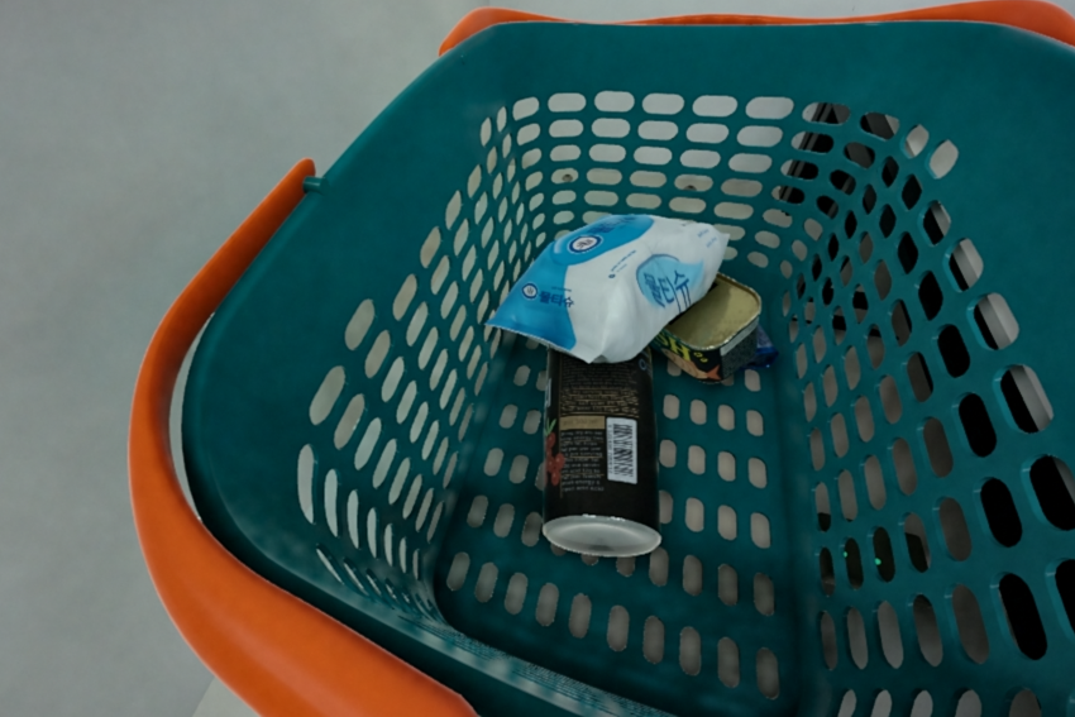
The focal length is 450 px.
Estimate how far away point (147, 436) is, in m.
0.093
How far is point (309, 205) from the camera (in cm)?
14.6
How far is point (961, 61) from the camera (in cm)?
22.4
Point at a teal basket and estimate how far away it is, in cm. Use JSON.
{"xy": [264, 340], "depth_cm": 13.5}
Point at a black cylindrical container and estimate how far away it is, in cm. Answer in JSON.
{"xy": [610, 502], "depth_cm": 21.8}
